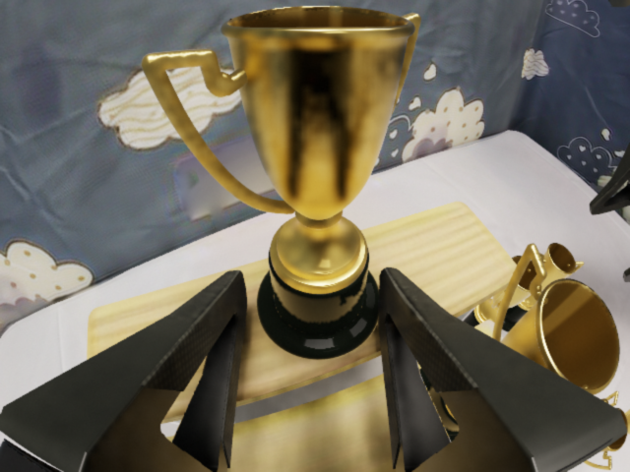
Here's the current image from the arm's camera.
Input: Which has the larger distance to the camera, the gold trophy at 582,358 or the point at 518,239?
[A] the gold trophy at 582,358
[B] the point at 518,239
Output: B
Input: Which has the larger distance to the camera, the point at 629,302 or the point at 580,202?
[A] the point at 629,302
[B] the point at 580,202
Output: B
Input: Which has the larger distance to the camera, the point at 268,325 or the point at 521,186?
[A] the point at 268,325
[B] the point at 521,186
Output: B
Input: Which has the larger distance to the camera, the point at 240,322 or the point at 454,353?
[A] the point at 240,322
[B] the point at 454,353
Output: A
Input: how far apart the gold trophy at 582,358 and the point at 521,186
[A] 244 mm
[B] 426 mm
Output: B
